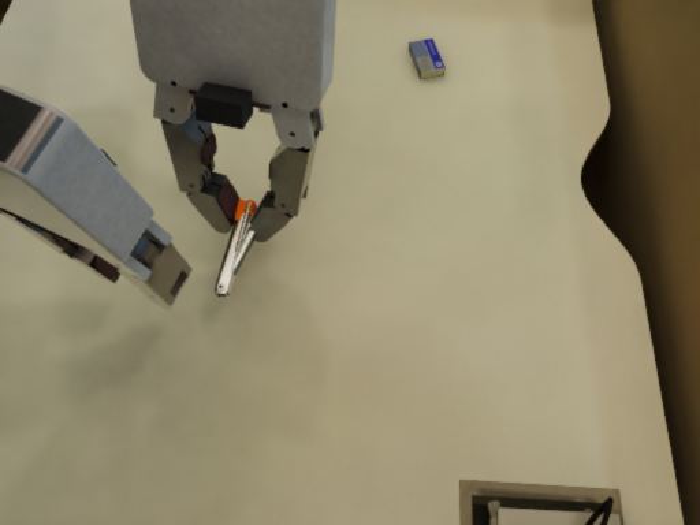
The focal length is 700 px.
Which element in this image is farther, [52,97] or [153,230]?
[52,97]

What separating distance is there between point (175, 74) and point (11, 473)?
0.386 metres

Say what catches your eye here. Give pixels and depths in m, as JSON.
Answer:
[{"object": "blue staple box", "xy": [424, 58], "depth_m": 0.882}, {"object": "silver stapler", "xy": [248, 208], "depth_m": 0.679}]

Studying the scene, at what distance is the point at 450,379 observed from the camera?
671 millimetres

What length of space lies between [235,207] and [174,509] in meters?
0.283

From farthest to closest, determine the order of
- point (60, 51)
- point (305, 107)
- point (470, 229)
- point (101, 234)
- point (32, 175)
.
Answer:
point (60, 51) → point (470, 229) → point (305, 107) → point (101, 234) → point (32, 175)

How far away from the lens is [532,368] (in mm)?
676

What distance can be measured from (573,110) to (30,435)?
0.698 metres

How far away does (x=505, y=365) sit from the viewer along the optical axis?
67.8 centimetres

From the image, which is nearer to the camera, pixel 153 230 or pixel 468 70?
pixel 153 230

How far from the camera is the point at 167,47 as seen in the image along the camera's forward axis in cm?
55.2

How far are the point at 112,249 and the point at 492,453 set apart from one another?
391 millimetres

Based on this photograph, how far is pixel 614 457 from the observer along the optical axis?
2.069 ft

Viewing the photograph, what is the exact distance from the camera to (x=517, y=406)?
65.6 cm

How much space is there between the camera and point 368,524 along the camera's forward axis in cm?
60.3

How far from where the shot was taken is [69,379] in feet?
2.216

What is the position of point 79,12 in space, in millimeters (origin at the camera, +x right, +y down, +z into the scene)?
(-371, -342, 956)

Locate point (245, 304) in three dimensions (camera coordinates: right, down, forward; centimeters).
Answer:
(-10.8, 4.3, 71.7)
